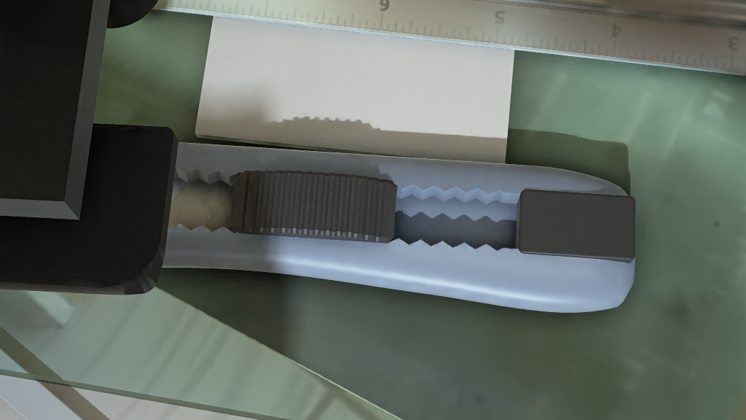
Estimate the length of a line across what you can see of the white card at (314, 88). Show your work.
Physical size: about 6.6 cm
Opposite edges: (204, 76), (509, 110)
Apparent size = sqrt((509 - 204)^2 + (110 - 76)^2) = 307 px
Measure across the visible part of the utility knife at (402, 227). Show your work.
Physical size: about 2.8 cm
Opposite edges: (396, 289), (411, 157)
Apparent size = sqrt((411 - 396)^2 + (289 - 157)^2) = 133 px
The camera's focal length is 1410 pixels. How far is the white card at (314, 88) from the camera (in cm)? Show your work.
Depth = focal length * physical size / apparent size = 1410 * 6.6 / 307 = 30.3 cm
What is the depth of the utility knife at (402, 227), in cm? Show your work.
Depth = focal length * physical size / apparent size = 1410 * 2.8 / 133 = 29.7 cm
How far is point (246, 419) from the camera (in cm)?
102.5
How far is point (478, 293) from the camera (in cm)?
28.2
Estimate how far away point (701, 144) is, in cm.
30.1
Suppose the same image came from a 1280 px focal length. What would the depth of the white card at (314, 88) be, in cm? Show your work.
Depth = focal length * physical size / apparent size = 1280 * 6.6 / 307 = 27.5 cm
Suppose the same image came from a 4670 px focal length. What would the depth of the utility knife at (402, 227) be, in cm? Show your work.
Depth = focal length * physical size / apparent size = 4670 * 2.8 / 133 = 98.3 cm
